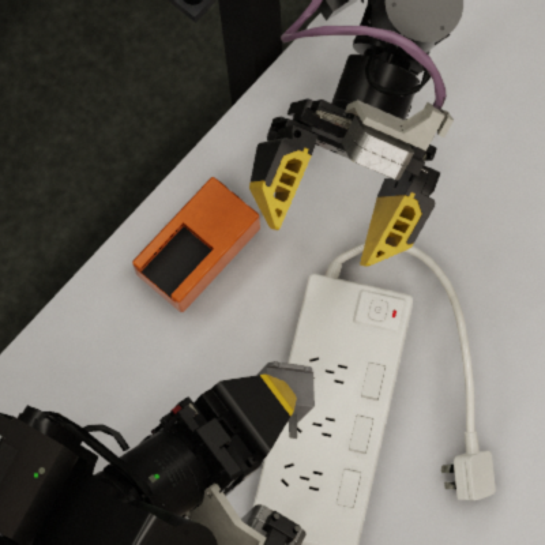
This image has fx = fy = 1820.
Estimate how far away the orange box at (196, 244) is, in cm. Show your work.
Real size ≈ 10.0 cm
Endpoints: (154, 290), (239, 198)
Apparent size = √((239 - 154)² + (290 - 198)²) = 125 px
Distance = focal length × real size / apparent size = 1820 × 10.0 / 125 = 145.6 cm
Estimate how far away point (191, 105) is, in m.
2.193
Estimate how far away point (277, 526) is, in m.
1.235
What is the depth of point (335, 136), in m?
1.356
